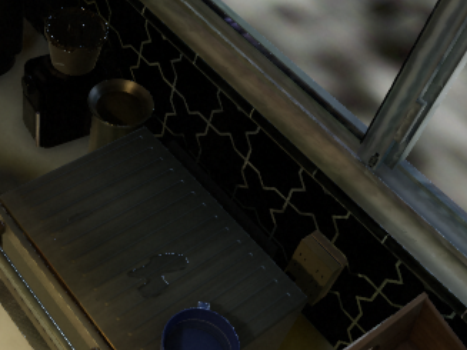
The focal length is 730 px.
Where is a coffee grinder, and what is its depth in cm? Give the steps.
Location: (66, 65)
Edge pixels: (62, 144), (66, 7)
Size in pixels = sqrt((66 - 62)^2 + (144 - 7)^2) = 137 px
Actual size ≈ 29.0 cm
Depth = focal length * actual size / size in pixels = 730 * 29.0 / 137 = 154.5 cm
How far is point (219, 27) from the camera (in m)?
1.346
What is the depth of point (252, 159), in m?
1.315
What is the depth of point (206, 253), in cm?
113.6
